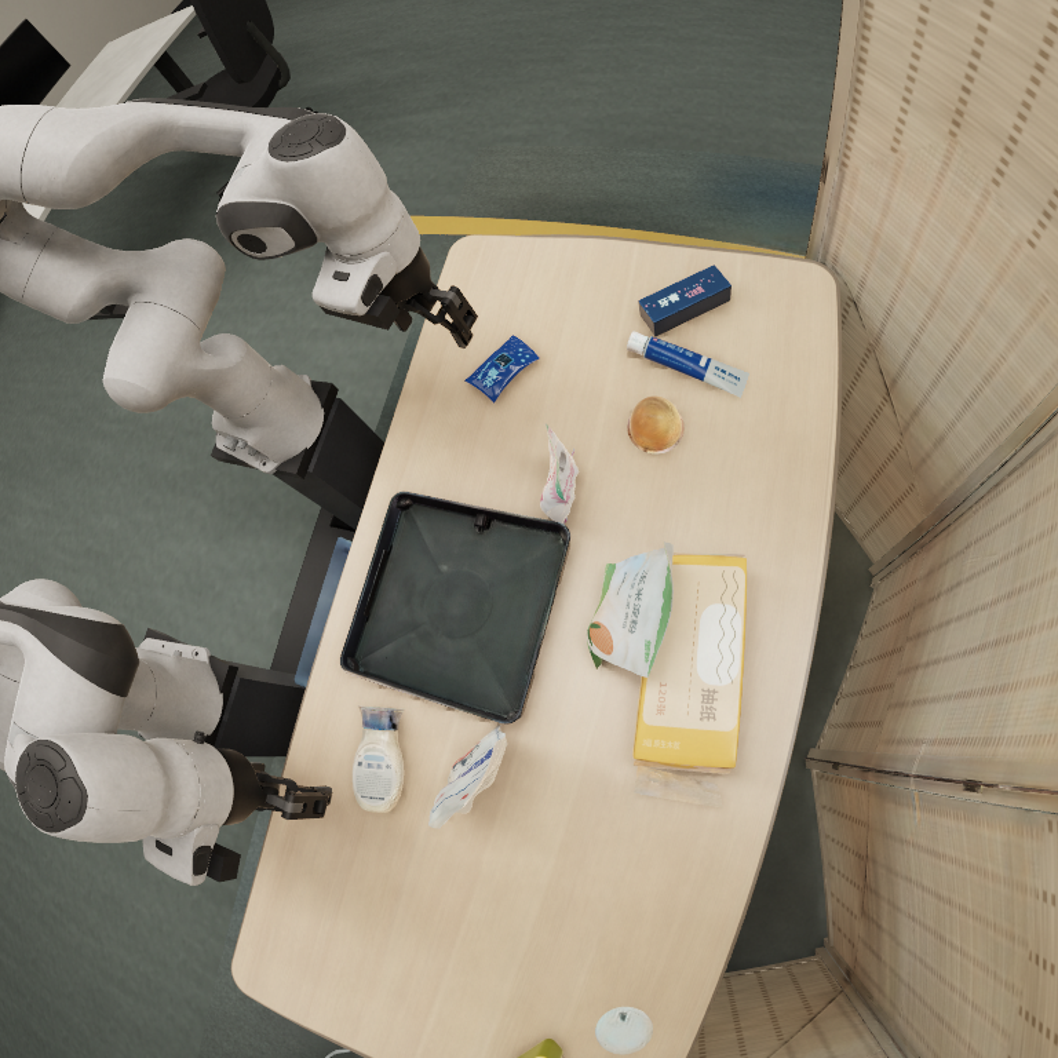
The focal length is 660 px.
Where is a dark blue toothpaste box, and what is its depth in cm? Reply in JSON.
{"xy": [706, 295], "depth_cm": 89.3}
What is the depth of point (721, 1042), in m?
0.861
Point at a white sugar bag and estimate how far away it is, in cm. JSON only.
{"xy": [474, 777], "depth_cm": 71.5}
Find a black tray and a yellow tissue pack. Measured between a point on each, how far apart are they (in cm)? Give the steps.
Black tray: at (453, 610), depth ≈ 92.1 cm
Yellow tissue pack: at (704, 653), depth ≈ 72.3 cm
Difference across the image ≈ 29.5 cm
Depth difference = 92.1 − 72.3 = 19.8 cm
Total distance = √(difference across the image² + depth difference²) = √(29.5² + 19.8²) = 35.5 cm
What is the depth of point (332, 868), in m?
0.865
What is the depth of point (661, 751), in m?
0.707
